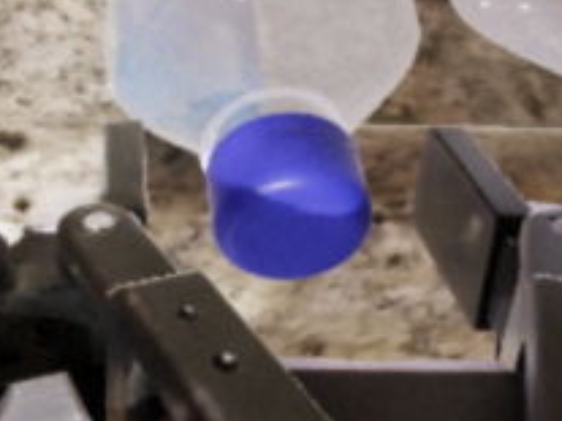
> Between point (28, 297) and the water bottle seen at (267, 14), how far is it?
About 8.6 cm
> Is the water bottle seen at (267, 14) at less than 30 cm from the camera? Answer yes or no.
Yes
> Where along the depth axis is point (319, 381), counting from the camera?
About 10.0 cm
> Work out how far point (549, 175) is from point (528, 101).
About 4.8 cm
